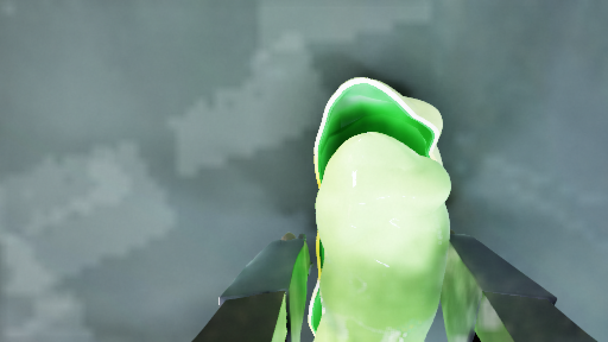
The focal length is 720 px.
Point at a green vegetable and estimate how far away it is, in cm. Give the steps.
Location: (358, 253)
Edges: (315, 208), (447, 213)
Apparent size = √((447 - 315)² + (213 - 208)²) = 132 px
Actual size ≈ 2.4 cm
Distance from the camera = focal length × actual size / apparent size = 720 × 2.4 / 132 = 13.1 cm
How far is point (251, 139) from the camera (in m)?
0.157
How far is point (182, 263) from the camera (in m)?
0.182
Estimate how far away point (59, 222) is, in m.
0.173
